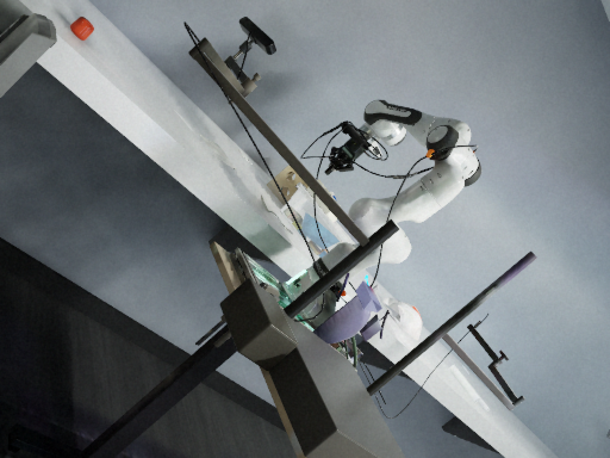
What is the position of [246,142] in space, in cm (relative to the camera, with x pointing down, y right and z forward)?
(-37.2, -25.4, 278.8)

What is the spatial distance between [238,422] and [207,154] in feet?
6.31

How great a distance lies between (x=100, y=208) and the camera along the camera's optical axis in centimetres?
273.3

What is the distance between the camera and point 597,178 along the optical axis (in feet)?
11.94

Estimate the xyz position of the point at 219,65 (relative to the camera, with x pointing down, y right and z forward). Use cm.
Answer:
(-38.6, -20.1, 152.6)

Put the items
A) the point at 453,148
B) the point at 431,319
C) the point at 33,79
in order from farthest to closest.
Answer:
the point at 431,319 → the point at 33,79 → the point at 453,148

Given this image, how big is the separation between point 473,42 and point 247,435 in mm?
2294

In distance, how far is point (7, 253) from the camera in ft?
8.81

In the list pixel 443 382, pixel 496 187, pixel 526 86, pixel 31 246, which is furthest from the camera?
pixel 496 187

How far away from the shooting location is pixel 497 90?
3.07 m

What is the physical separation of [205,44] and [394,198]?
756 mm

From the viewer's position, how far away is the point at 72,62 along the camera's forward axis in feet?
5.36

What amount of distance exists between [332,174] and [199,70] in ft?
2.68

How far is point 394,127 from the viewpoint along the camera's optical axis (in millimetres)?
2295

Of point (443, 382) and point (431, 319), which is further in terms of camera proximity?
point (431, 319)

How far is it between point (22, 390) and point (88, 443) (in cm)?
31.2

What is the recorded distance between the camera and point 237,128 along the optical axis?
2738 millimetres

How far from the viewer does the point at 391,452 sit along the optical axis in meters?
1.50

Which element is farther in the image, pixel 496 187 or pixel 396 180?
pixel 496 187

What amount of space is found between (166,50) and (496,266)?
2.28 metres

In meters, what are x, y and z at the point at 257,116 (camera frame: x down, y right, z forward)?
(-0.261, -0.109, 1.499)

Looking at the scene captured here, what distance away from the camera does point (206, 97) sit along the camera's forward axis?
2.62 metres

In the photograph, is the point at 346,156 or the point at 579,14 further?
the point at 579,14
